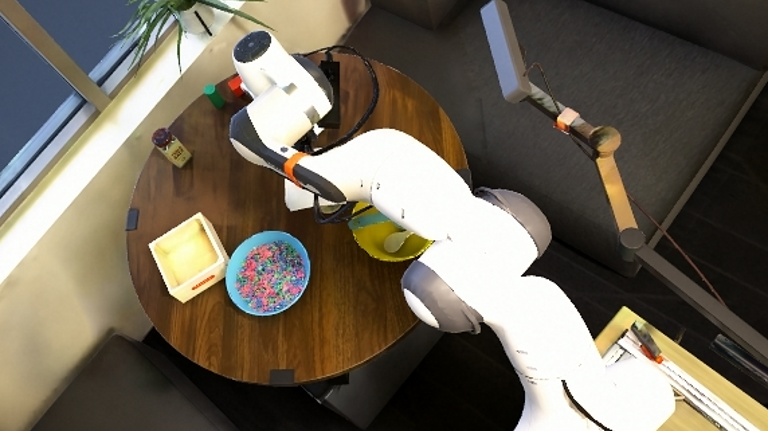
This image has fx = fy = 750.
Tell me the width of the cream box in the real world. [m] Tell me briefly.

roughly 0.14 metres

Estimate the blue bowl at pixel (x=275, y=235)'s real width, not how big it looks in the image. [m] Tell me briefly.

0.17 metres wide.

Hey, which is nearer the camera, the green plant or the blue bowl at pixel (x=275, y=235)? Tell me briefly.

Looks like the blue bowl.

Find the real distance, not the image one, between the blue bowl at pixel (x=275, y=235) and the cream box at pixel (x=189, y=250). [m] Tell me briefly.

They're about 0.22 metres apart.

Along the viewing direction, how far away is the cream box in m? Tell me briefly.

Close to 1.62 metres.

